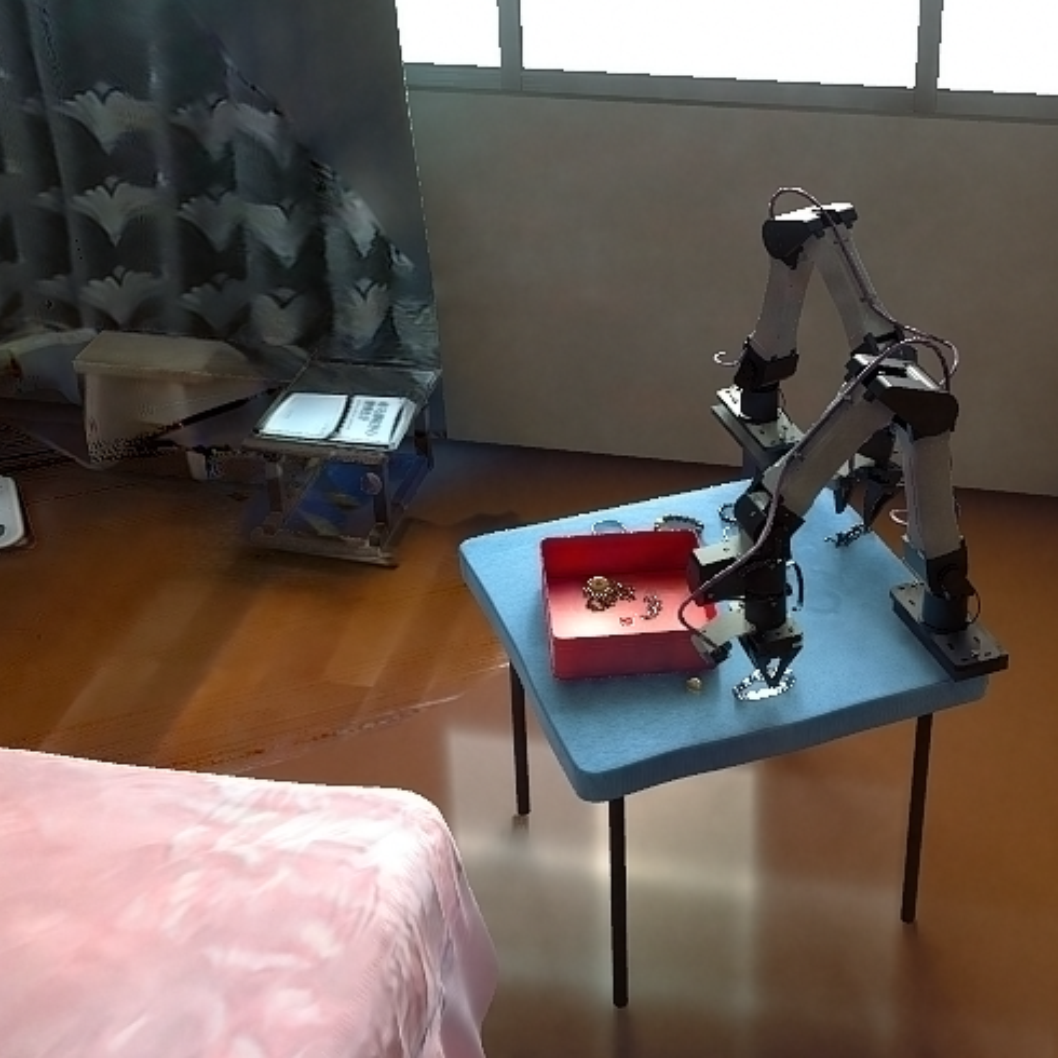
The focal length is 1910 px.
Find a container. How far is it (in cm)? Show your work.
Pixel: (169, 417)
Endpoints: (185, 476), (197, 339)
Apparent size = √((197 − 185)² + (476 − 339)²) = 138 px
Physical size ≈ 29.7 cm
Depth = focal length × physical size / apparent size = 1910 × 29.7 / 138 = 411.1 cm
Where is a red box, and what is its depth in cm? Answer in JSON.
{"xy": [612, 653], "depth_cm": 260.8}
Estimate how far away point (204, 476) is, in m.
4.117
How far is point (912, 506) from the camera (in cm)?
251.7
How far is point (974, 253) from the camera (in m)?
3.745
